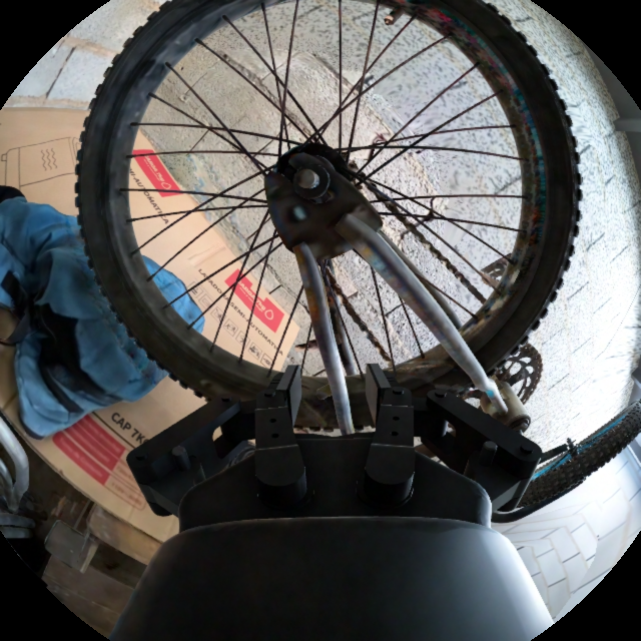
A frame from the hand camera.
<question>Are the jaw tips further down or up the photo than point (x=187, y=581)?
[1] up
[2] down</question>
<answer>1</answer>
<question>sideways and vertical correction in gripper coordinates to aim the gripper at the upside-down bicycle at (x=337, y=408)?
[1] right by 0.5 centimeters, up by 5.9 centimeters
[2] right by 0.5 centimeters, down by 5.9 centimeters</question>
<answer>2</answer>
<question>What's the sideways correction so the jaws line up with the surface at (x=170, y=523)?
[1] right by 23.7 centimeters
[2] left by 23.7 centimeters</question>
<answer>2</answer>
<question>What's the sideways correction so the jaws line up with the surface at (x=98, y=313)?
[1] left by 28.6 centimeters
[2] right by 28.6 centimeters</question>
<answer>1</answer>
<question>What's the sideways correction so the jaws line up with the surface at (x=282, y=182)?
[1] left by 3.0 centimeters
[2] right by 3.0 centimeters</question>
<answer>1</answer>
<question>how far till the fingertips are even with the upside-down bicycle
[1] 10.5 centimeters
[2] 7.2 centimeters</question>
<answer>2</answer>
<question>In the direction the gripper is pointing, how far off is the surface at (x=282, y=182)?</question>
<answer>0.8 centimeters</answer>
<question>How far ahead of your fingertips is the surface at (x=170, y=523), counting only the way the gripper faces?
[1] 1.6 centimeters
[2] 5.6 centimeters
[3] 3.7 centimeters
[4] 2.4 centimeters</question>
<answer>2</answer>
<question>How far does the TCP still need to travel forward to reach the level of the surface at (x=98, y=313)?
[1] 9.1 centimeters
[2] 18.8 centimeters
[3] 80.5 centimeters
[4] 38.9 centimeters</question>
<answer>1</answer>
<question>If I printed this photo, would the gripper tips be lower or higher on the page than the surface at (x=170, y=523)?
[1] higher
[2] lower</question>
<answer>1</answer>
